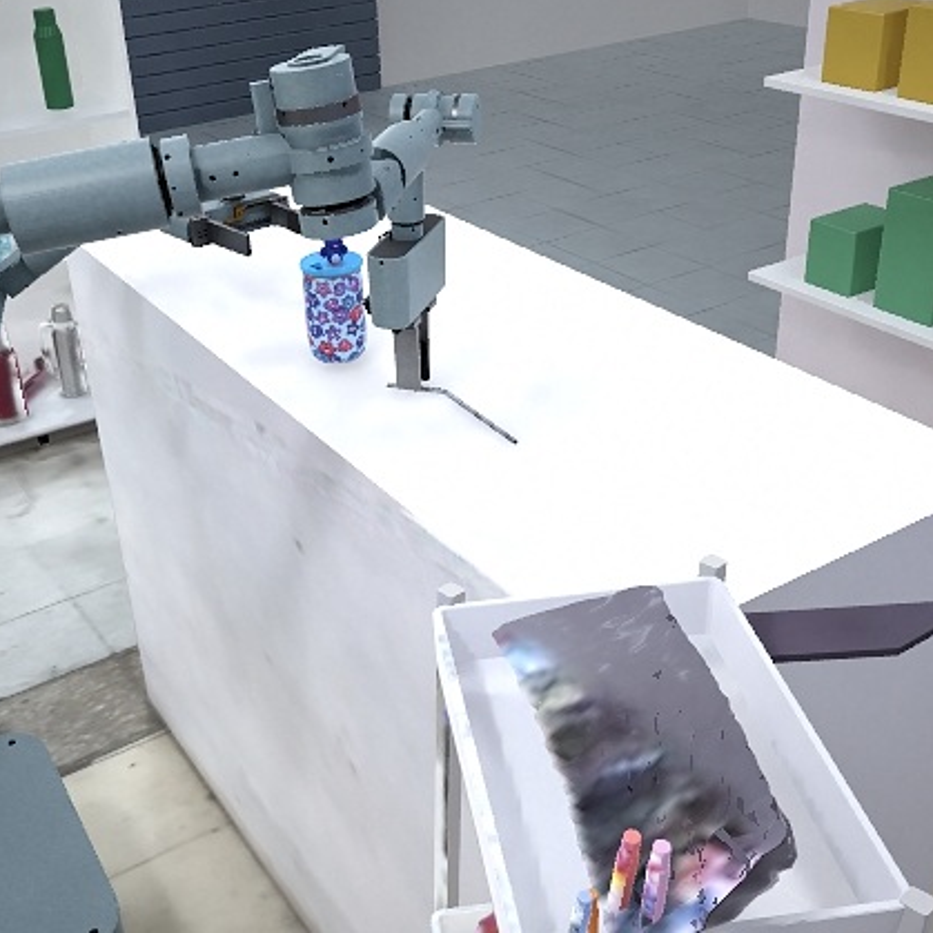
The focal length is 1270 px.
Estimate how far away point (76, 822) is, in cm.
182.8
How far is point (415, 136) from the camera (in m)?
1.214
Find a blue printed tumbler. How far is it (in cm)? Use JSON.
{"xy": [330, 339], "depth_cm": 157.6}
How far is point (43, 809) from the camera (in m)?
1.855
